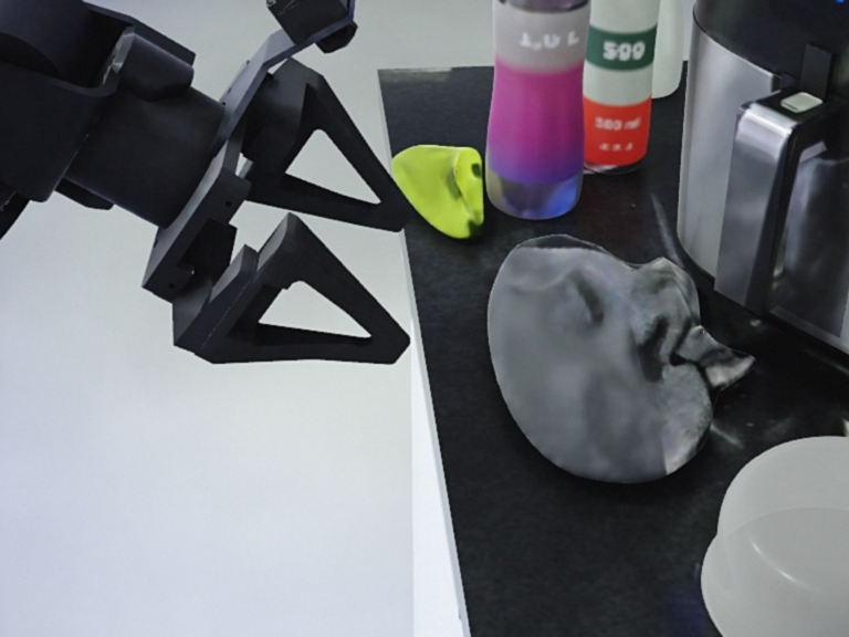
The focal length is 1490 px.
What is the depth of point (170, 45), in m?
0.610
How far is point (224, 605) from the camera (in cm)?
192.8
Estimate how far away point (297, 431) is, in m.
2.222
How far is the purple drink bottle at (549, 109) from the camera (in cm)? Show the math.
Real size: about 6.8 cm
Edge pixels: (490, 106), (583, 111)
Size in pixels = sqrt((583 - 490)^2 + (111 - 106)^2) = 93 px
Depth = focal length * real size / size in pixels = 1490 * 6.8 / 93 = 108.9 cm
